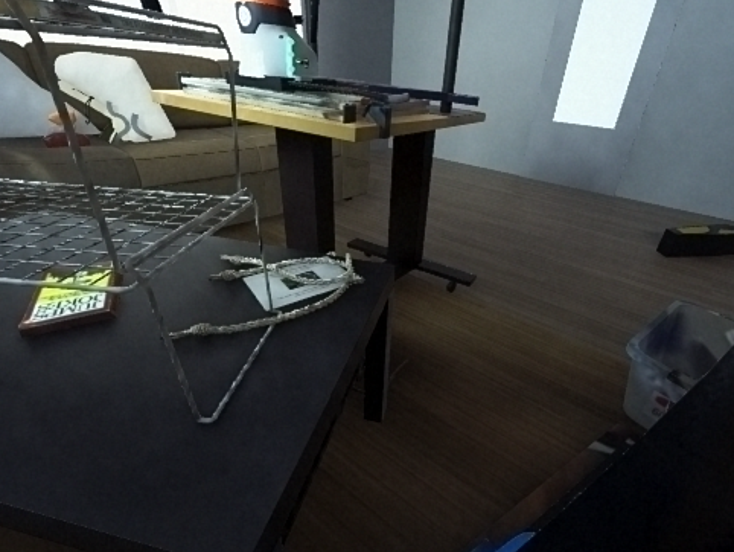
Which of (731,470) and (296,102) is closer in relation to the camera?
(731,470)

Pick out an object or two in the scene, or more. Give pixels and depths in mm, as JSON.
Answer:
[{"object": "beige rope", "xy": [317, 261], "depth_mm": 752}, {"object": "white printed paper", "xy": [280, 284], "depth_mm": 682}]

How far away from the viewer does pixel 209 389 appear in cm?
47.4

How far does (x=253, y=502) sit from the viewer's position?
1.165ft

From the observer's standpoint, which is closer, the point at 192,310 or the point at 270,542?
the point at 270,542

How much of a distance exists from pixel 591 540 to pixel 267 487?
0.28 meters

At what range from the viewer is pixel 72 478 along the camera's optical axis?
1.267ft

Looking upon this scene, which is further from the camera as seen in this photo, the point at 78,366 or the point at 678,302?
the point at 678,302

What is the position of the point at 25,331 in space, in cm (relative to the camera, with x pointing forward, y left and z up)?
(56.1, 46.1, -7.3)

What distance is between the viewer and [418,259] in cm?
151.8

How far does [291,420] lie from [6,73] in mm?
2042

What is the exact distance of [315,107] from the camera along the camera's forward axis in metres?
0.75

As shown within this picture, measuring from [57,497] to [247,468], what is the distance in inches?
6.31

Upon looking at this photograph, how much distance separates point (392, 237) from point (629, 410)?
104.7cm

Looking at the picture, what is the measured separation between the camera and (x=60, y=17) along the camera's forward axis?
0.855 ft

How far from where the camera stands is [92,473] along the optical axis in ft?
1.28

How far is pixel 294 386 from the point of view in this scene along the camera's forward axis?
1.553ft

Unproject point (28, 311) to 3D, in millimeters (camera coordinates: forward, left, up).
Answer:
(591, 482, -48)
